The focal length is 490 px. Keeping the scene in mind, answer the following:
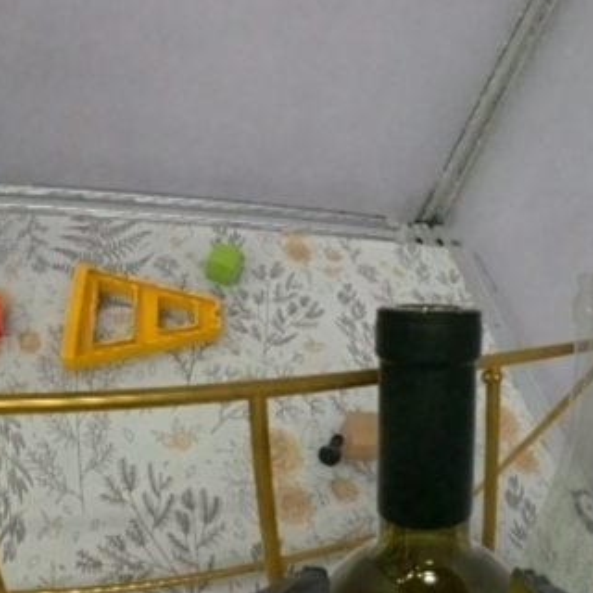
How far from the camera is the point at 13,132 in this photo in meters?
0.504

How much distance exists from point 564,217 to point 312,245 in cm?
25.8

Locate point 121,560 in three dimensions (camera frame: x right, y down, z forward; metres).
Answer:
(-0.118, 0.159, 0.268)

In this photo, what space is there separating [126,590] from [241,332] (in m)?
0.225

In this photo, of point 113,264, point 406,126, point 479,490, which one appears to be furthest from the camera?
point 406,126

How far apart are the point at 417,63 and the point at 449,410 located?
49.0 centimetres

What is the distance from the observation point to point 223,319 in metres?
0.421

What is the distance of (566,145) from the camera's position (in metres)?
0.418

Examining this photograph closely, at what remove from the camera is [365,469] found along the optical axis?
348mm

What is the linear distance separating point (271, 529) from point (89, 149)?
52.7cm

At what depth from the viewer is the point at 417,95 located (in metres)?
0.534

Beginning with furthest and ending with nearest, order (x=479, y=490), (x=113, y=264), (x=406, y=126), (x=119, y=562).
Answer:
(x=406, y=126) > (x=113, y=264) > (x=479, y=490) > (x=119, y=562)

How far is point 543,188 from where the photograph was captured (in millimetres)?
451

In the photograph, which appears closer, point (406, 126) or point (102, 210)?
point (102, 210)

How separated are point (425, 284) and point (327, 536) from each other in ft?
0.970

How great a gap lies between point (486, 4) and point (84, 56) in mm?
437

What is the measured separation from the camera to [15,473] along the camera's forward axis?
0.288 metres

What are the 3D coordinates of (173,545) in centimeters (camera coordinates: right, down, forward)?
(-8.6, 15.4, 28.3)

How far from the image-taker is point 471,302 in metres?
0.507

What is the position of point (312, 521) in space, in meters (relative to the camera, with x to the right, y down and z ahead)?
(0.004, 0.151, 0.312)

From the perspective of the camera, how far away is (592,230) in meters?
0.385

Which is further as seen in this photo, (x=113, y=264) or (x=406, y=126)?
(x=406, y=126)
